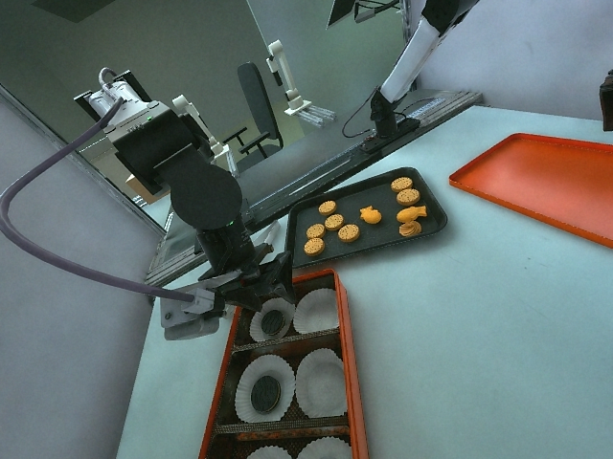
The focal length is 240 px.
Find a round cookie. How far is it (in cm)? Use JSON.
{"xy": [407, 200], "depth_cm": 52.7}
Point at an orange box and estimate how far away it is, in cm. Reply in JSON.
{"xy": [352, 408], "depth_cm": 27.2}
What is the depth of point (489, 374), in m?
0.284
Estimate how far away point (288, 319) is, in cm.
44.5
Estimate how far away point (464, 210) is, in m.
0.463
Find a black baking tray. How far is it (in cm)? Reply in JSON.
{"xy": [351, 208], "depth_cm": 60.4}
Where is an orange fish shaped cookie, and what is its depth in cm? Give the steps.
Location: (411, 215)
Opposite edges: (397, 218), (426, 209)
Size in the image = √((426 − 397)² + (218 − 209)²) = 30 px
True size ≈ 6.0 cm
Depth = focal length × true size ÷ size in the image = 240 × 6.0 ÷ 30 = 48.0 cm
